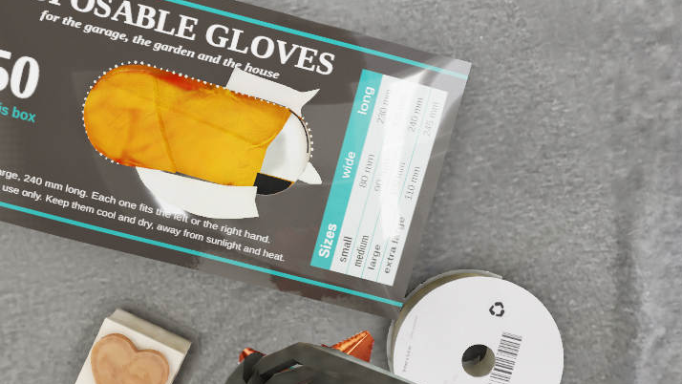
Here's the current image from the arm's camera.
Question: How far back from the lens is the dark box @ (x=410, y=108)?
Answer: Seen from the camera, the dark box @ (x=410, y=108) lies at a depth of 20.6 centimeters.

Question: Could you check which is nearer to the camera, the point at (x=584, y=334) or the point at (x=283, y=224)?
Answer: Between the point at (x=584, y=334) and the point at (x=283, y=224), the one closer to the camera is the point at (x=283, y=224).

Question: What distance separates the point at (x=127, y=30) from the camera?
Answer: Looking through the camera, the point at (x=127, y=30) is about 19.3 centimeters away.

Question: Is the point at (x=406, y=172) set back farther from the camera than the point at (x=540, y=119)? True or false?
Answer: False

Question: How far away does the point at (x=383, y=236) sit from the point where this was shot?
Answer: In camera coordinates, the point at (x=383, y=236) has a depth of 21.1 centimeters.

